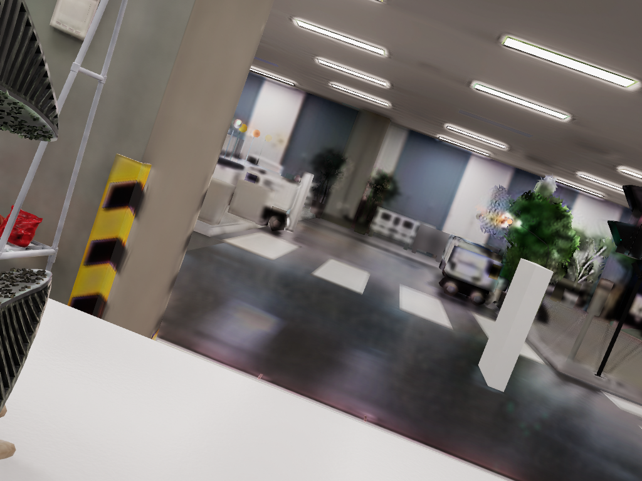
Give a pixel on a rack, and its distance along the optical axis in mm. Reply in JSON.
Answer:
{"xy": [7, 248], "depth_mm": 1870}

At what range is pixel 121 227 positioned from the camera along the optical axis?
2102mm

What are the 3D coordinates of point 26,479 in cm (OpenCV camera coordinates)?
(-12.8, 10.4, 29.7)

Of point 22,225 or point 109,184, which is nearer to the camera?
point 22,225

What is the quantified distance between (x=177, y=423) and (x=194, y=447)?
2.7 cm

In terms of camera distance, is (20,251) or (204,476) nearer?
(204,476)

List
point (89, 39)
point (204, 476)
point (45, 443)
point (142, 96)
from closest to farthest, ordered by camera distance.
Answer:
point (45, 443) < point (204, 476) < point (89, 39) < point (142, 96)

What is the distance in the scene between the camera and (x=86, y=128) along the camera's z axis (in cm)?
196.8

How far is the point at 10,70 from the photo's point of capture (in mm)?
156

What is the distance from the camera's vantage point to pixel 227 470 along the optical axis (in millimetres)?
369

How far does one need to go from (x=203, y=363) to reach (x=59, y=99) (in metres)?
1.463

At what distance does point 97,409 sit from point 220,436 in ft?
0.240

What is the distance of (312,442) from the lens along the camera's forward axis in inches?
17.60

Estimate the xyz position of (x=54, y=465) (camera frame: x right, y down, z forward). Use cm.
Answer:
(-12.3, 10.4, 31.4)

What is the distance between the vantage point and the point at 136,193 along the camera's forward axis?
6.964ft

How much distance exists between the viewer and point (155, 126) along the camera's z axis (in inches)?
82.43

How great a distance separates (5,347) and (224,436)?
0.867 ft

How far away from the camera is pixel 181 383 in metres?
0.463
